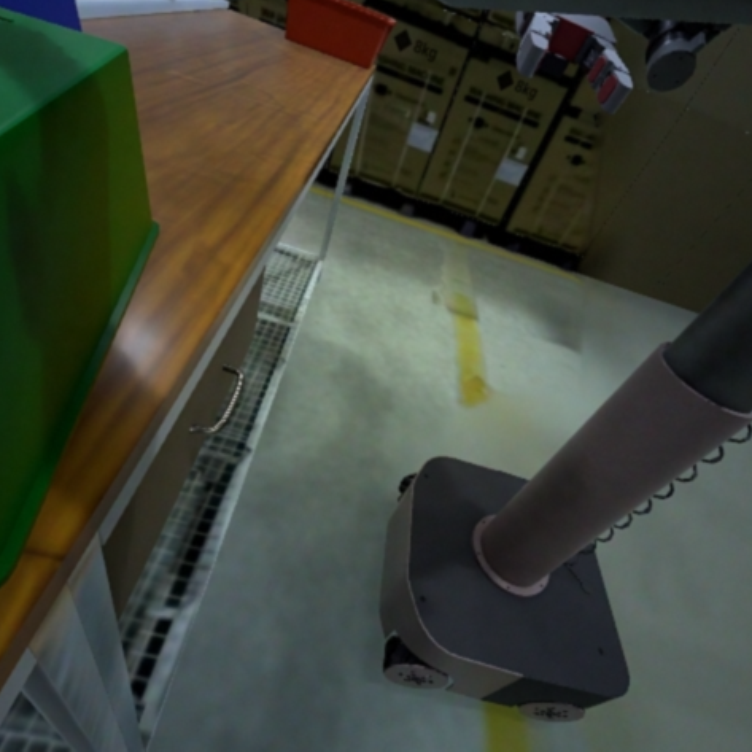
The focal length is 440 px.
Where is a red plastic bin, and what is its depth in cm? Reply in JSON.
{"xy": [306, 7], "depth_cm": 133.0}
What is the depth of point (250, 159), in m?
0.588
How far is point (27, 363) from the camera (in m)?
0.192
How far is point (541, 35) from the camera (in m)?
0.583
